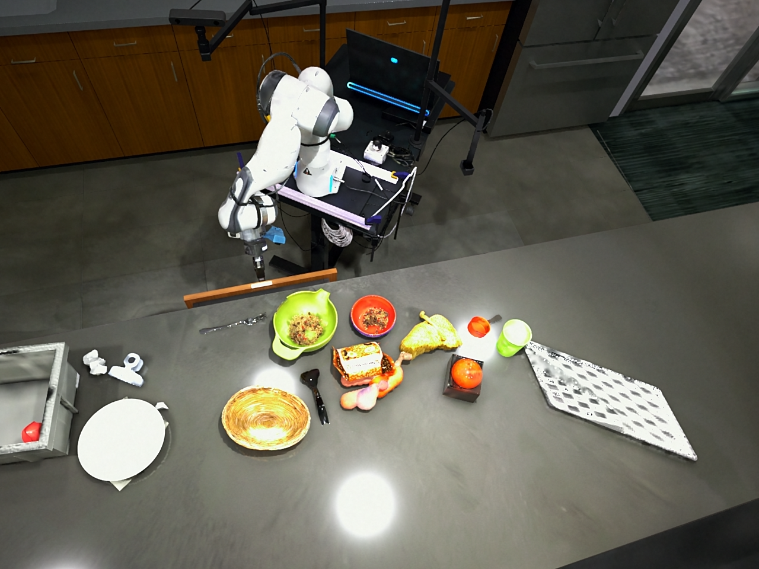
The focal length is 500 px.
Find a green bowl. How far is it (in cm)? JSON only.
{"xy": [295, 303], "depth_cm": 156.3}
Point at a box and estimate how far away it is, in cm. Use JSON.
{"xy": [462, 370], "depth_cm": 142.6}
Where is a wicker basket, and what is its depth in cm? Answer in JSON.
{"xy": [265, 406], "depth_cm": 142.6}
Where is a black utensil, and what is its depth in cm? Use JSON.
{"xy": [322, 414], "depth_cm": 143.5}
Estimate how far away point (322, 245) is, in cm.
230.2
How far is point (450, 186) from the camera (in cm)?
317.4
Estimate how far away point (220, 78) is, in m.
2.683
